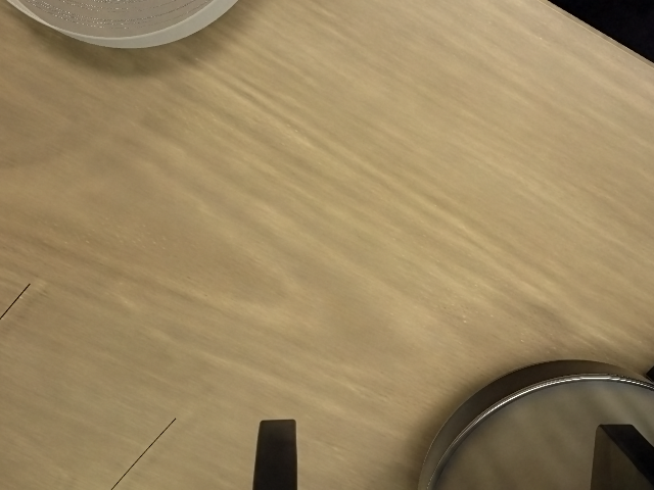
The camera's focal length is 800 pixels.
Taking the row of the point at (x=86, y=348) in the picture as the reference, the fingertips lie below it.
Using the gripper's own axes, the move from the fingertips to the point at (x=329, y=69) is 1.6 centimeters left, 8.0 centimeters up and 19.0 centimeters forward.
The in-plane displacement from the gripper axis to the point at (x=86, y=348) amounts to 12.5 centimeters left and 4.2 centimeters down.
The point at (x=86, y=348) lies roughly 23.0 centimeters from the fingertips.
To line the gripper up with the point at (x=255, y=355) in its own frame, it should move 4.9 centimeters left and 4.6 centimeters down.
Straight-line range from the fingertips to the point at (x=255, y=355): 20.1 centimeters.
